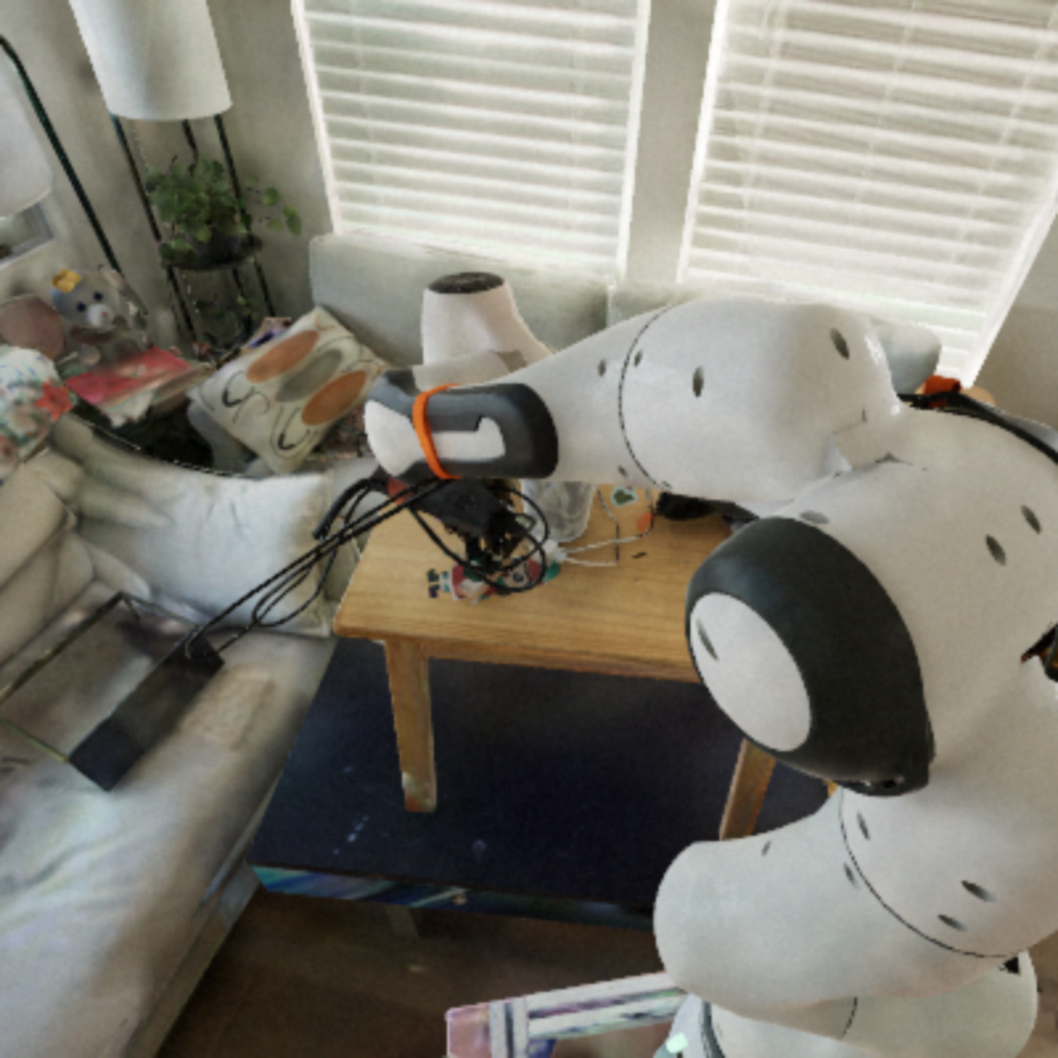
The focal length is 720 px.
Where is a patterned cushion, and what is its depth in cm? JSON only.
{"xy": [284, 421], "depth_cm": 176.9}
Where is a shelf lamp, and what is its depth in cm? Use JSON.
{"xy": [181, 43], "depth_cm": 158.6}
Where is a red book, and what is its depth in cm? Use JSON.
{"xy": [115, 392], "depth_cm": 175.4}
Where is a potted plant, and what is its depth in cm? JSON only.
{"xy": [218, 236], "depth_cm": 190.5}
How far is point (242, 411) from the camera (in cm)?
173.3
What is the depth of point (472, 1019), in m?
0.775
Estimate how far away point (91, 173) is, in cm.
191.2
